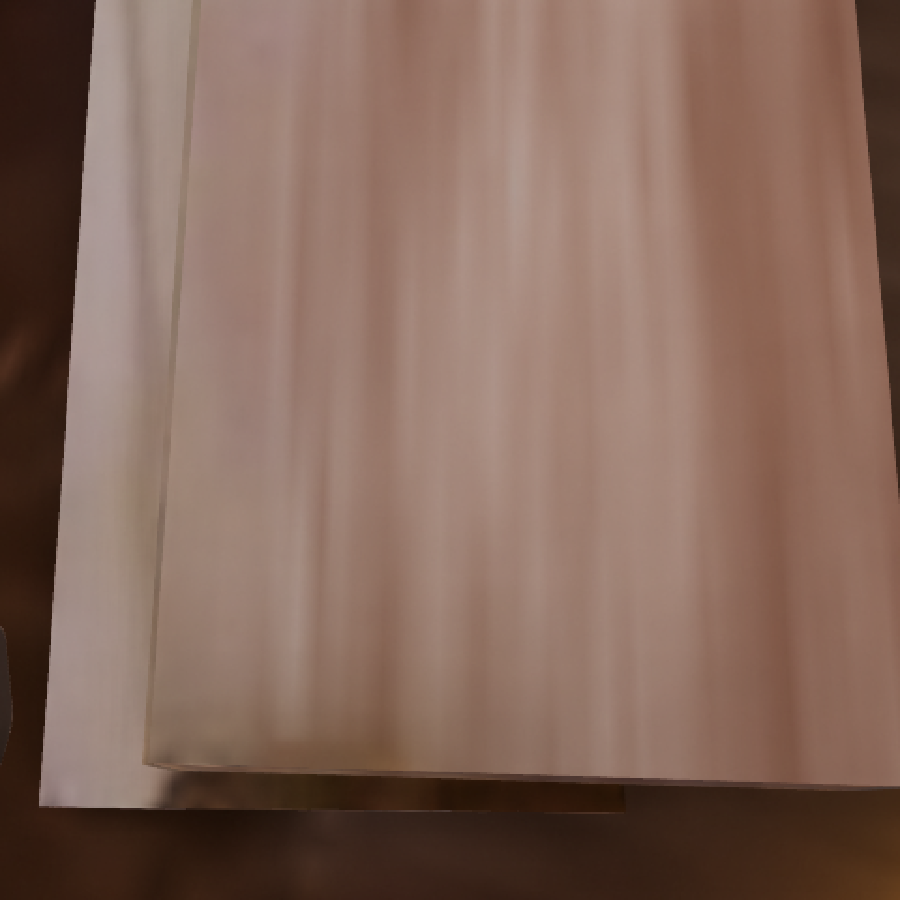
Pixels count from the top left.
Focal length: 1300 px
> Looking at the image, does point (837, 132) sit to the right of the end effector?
Yes.
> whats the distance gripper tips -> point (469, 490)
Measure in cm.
2.5 cm.
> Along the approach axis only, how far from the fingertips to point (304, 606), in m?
0.016 m.
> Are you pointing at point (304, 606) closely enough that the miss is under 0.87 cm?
No.
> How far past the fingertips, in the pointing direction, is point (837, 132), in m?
0.047 m.
